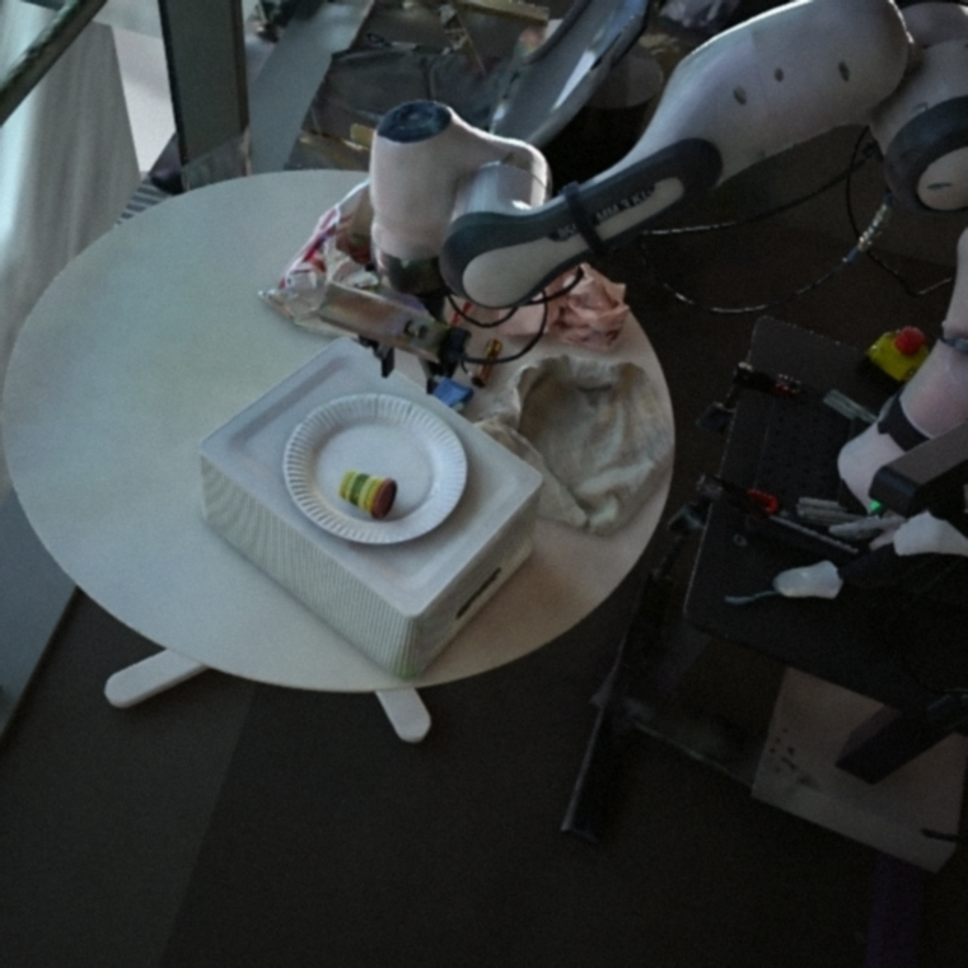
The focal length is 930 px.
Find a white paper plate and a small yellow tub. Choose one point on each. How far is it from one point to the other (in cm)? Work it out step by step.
White paper plate: pixel (392, 445), depth ≈ 117.3 cm
Small yellow tub: pixel (354, 484), depth ≈ 108.3 cm
Gap in the image plane ≈ 6.1 cm
Depth gap = 117.3 − 108.3 = 9.0 cm
Total distance = √(gap in the image plane² + depth gap²) = √(6.1² + 9.0²) = 10.9 cm
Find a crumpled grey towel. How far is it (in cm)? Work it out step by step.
Pixel: (592, 463)
Edge pixels: (533, 360), (638, 512)
Apparent size = √((638 − 533)² + (512 − 360)²) = 185 px
Actual size ≈ 27.6 cm
Distance from the camera = focal length × actual size ÷ apparent size = 930 × 27.6 ÷ 185 = 138.7 cm
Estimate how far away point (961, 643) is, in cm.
118.1
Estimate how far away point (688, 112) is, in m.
0.765
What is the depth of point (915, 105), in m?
0.752
